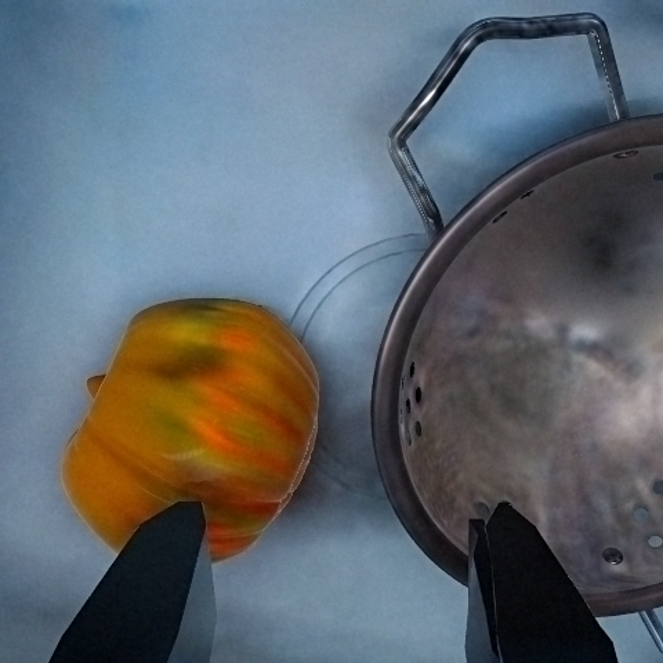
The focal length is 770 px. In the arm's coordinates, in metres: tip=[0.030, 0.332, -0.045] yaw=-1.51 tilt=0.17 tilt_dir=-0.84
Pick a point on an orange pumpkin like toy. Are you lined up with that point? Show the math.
Orange pumpkin like toy: at (220, 380)
Spot straight below the gripper: (318, 443)
Offset right in the image ≈ -0.020 m
Offset up in the image ≈ 0.029 m
Image right, in the arm's axes = (cos(yaw), sin(yaw)) = (cos(-1.51), sin(-1.51)) = (0.061, -0.998)
Image up, in the arm's axes = (-sin(yaw), cos(yaw)) = (0.998, 0.061)
Move = offset right · image right + offset up · image up = -0.020 · (0.061, -0.998) + 0.029 · (0.998, 0.061) = (0.028, 0.022) m
Goal = tip + move = (0.030, 0.332) + (0.028, 0.022) = (0.058, 0.354) m
Distance to move = √(0.028² + 0.022²) = 0.036 m
Lined up (within 0.02 m)? 0.036 ≥ 0.02, so no
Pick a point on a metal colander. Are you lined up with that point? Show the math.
Metal colander: at (652, 352)
Spot straight below the gripper: (318, 443)
Offset right in the image ≈ 0.075 m
Offset up in the image ≈ 0.024 m
Image right, in the arm's axes = (cos(yaw), sin(yaw)) = (cos(-1.51), sin(-1.51)) = (0.061, -0.998)
Image up, in the arm's axes = (-sin(yaw), cos(yaw)) = (0.998, 0.061)
Move = offset right · image right + offset up · image up = 0.075 · (0.061, -0.998) + 0.024 · (0.998, 0.061) = (0.029, -0.073) m
Goal = tip + move = (0.030, 0.332) + (0.029, -0.073) = (0.059, 0.259) m
Distance to move = √(0.029² + (-0.073)²) = 0.079 m
Lined up (within 0.02 m)? 0.079 ≥ 0.02, so no
